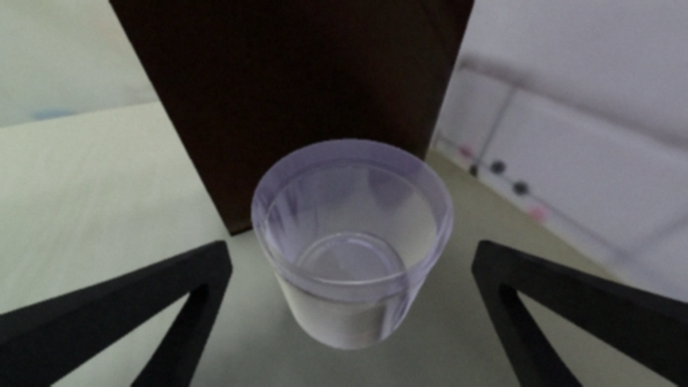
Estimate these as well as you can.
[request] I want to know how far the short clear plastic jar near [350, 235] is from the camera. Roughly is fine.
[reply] It's 8 cm away.
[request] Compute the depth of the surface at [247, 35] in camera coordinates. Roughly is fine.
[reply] Depth: 11 cm.
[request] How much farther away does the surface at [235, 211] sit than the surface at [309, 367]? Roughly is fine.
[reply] Looks like 4 cm.
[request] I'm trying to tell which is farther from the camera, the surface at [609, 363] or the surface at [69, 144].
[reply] The surface at [69, 144], I'd say.
